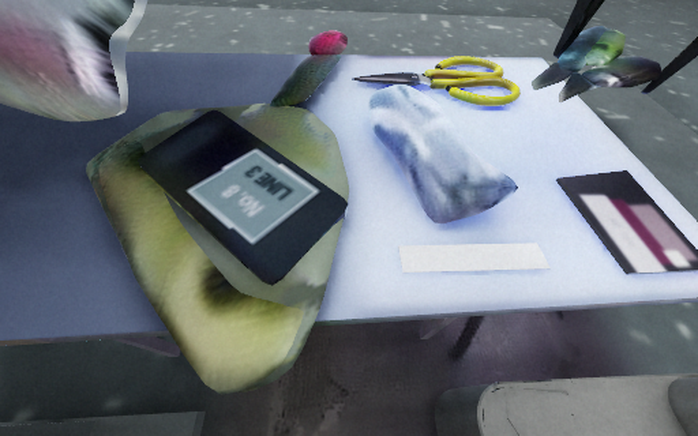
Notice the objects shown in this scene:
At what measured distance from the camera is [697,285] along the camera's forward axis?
0.180 metres

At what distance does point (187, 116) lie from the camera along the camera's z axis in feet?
0.762

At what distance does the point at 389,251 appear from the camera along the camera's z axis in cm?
18.5

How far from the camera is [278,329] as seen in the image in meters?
0.138

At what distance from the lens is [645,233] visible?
198mm

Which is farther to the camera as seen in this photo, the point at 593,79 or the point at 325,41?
the point at 325,41

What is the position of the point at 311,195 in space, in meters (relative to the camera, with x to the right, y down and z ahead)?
(-0.027, -0.016, 0.189)

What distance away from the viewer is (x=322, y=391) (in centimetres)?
55.8

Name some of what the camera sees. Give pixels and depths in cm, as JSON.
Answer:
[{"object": "dark card", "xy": [620, 195], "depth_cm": 22.0}, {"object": "black phone", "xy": [265, 187], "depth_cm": 18.8}, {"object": "thread snips", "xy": [611, 66], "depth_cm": 17.1}, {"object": "marker", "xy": [323, 48], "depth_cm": 31.1}, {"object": "yellow scissors", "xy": [435, 76], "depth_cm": 32.0}, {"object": "flat white strip", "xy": [513, 258], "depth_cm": 18.3}]

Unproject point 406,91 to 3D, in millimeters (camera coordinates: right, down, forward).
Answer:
(52, -113, 236)

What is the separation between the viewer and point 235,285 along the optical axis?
15.1cm

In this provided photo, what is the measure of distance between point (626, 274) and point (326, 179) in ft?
0.718

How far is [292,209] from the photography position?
0.180 metres

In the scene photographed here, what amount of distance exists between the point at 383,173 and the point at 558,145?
0.184 metres

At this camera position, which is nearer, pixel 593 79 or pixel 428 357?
pixel 593 79

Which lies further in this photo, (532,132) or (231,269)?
(532,132)

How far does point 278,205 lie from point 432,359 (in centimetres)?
58.8

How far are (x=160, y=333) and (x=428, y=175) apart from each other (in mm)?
200
